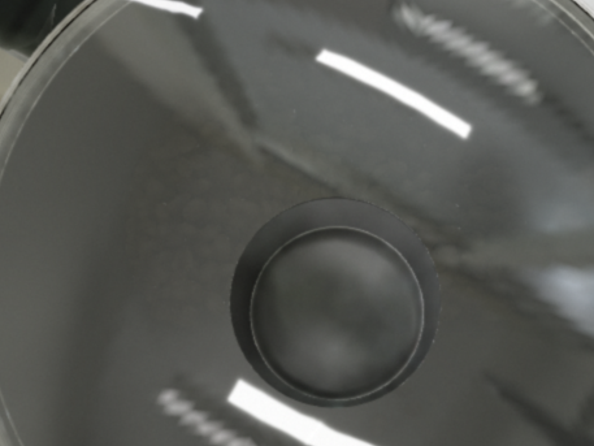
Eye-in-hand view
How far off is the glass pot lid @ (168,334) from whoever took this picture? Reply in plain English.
I'd say 18.9 cm.
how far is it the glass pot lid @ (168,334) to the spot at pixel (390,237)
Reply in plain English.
7.2 cm
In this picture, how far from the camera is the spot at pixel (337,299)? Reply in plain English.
Its depth is about 15.6 cm.
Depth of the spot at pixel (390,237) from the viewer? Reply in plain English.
Maybe 17.9 cm.
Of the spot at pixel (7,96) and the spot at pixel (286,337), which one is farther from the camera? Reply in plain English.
Probably the spot at pixel (7,96).
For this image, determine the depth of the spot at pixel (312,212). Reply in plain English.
About 18.1 cm from the camera.
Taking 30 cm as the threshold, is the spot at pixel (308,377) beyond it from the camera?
nope
